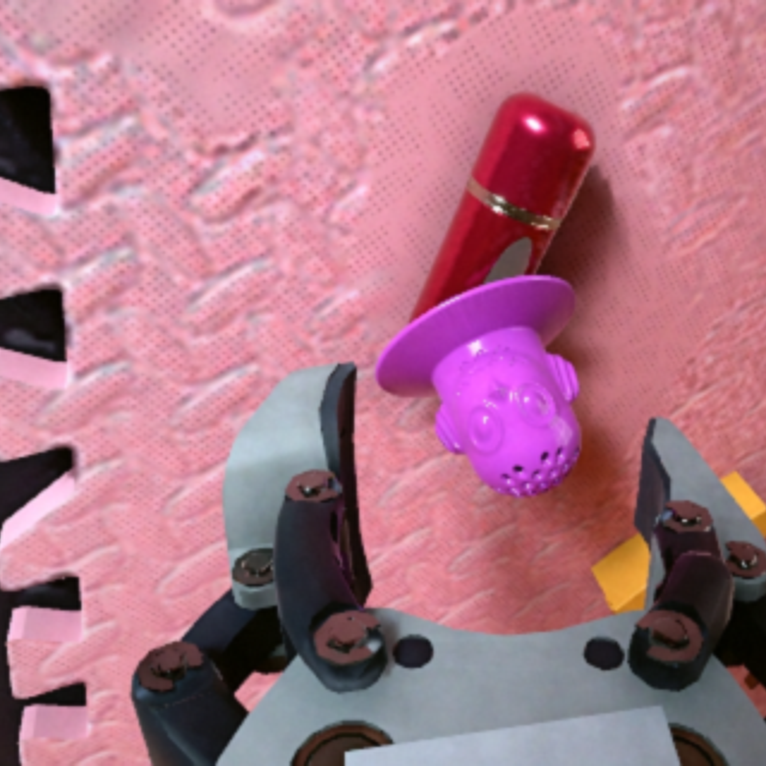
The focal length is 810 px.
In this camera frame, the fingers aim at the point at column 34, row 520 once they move down.
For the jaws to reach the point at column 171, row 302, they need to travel 83 millimeters left, 19 millimeters up and 27 millimeters forward.
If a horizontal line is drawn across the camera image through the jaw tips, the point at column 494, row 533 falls below it.
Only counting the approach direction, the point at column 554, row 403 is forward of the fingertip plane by 11 millimeters.
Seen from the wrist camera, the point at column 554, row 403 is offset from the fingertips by 13 millimeters right.
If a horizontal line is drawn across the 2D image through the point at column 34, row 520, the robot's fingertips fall above it.
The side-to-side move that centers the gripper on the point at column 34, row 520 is 130 millimeters left.
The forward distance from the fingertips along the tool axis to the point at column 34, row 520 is 17 millimeters.
